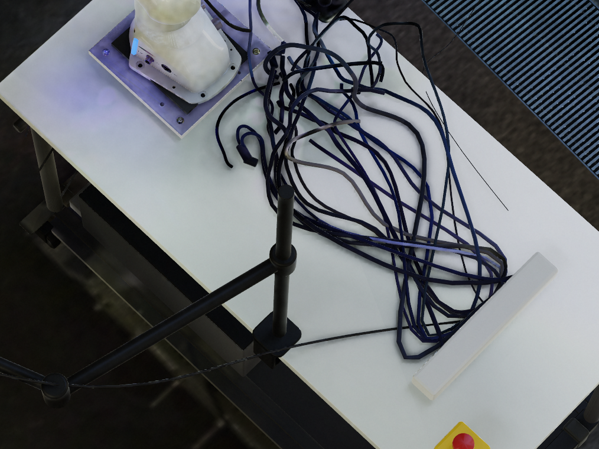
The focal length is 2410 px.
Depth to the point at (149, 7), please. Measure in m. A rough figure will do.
4.2
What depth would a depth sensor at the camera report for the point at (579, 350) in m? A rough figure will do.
4.4
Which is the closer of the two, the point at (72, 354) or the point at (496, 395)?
point at (496, 395)
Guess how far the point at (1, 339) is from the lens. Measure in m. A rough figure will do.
5.2
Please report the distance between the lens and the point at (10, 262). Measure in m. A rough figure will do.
5.2
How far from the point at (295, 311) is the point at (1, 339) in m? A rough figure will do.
1.0
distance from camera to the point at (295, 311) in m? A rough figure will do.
4.4
